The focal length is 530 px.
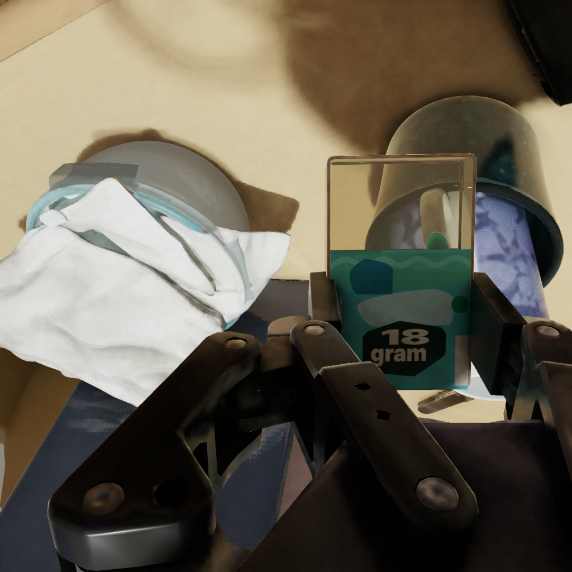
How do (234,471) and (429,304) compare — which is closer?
(429,304)

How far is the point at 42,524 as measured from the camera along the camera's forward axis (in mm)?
361

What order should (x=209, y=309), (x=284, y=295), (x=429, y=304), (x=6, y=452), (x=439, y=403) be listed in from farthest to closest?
(x=6, y=452) > (x=439, y=403) > (x=284, y=295) > (x=209, y=309) > (x=429, y=304)

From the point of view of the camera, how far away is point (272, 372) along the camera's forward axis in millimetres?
119

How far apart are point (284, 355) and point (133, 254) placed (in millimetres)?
260

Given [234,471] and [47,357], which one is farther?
[47,357]

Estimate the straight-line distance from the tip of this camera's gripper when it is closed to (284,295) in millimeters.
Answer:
298

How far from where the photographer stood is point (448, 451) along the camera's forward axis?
0.092 m

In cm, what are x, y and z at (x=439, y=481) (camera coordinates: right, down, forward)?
(2.1, 2.7, 7.5)

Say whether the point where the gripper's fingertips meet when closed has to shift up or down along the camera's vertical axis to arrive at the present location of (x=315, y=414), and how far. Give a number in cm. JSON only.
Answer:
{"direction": "down", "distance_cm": 2.3}

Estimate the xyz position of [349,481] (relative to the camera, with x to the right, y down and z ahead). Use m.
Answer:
(0.010, 0.031, 0.085)

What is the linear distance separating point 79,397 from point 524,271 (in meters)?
0.346

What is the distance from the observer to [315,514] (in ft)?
0.261

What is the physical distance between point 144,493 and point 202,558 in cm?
1.3

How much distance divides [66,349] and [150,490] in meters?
0.347

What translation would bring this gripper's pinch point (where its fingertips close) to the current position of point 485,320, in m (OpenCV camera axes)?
(0.020, 0.006, -0.027)

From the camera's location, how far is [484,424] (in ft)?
0.323

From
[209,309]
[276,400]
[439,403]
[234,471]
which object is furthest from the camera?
[439,403]

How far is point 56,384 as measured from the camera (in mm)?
1227

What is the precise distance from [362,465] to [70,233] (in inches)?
12.74

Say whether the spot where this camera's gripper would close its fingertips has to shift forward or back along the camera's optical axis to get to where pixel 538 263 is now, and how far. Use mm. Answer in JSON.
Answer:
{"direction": "forward", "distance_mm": 127}

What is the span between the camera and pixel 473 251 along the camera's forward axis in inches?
6.21

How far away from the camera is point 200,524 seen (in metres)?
0.077

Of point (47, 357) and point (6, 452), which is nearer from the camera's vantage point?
point (47, 357)

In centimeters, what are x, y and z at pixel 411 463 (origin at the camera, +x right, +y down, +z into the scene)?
(1.9, 2.6, 7.9)

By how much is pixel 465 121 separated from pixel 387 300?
0.601ft

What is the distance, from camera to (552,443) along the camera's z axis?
8.9 cm
